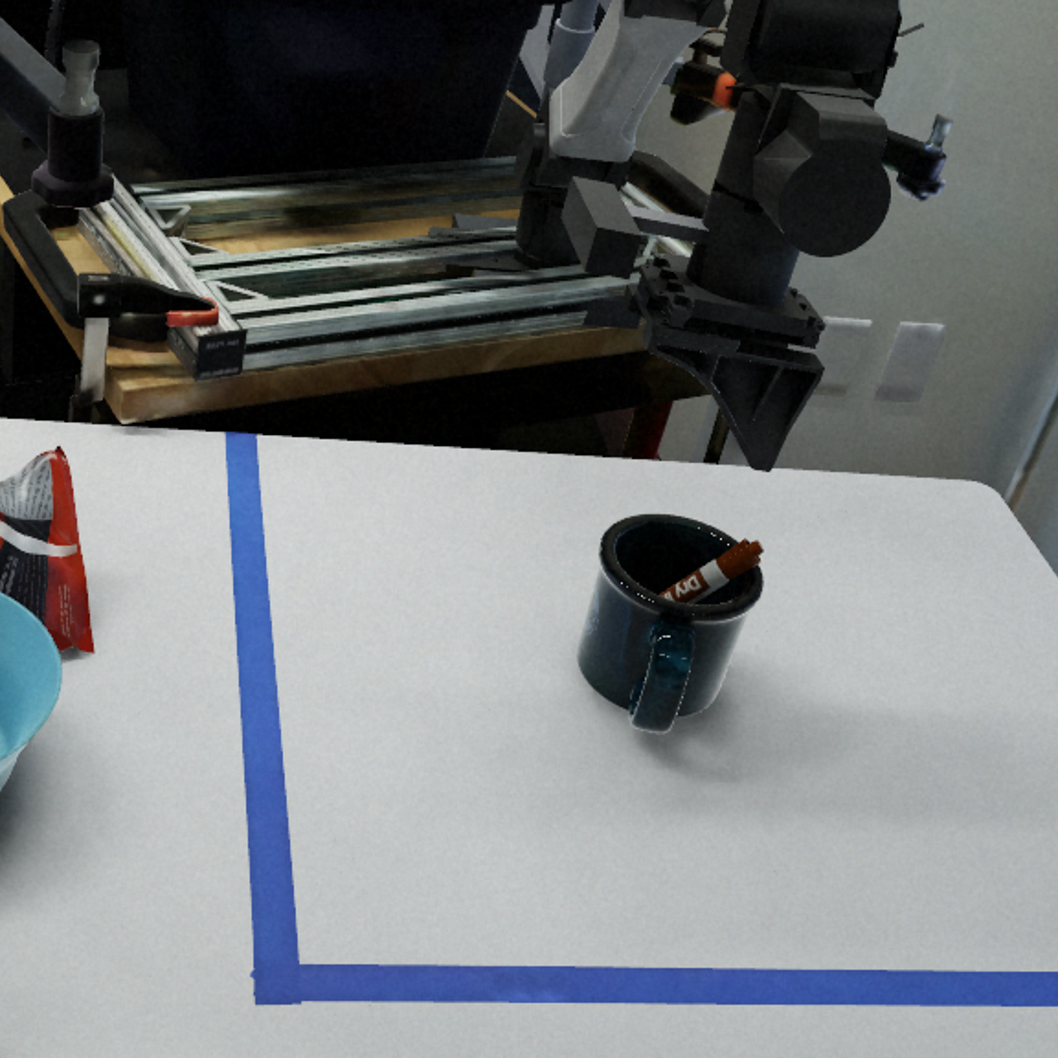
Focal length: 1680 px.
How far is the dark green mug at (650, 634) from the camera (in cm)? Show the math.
Actual span ≈ 13.2 cm
Opposite edges: (619, 706), (701, 521)
Apparent span = sqrt((701 - 619)^2 + (706 - 521)^2) = 202 px
Depth = focal length * actual span / apparent span = 1680 * 13.2 / 202 = 109.8 cm
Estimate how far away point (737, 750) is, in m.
1.05
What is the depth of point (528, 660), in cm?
109.4
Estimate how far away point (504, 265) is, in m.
1.40
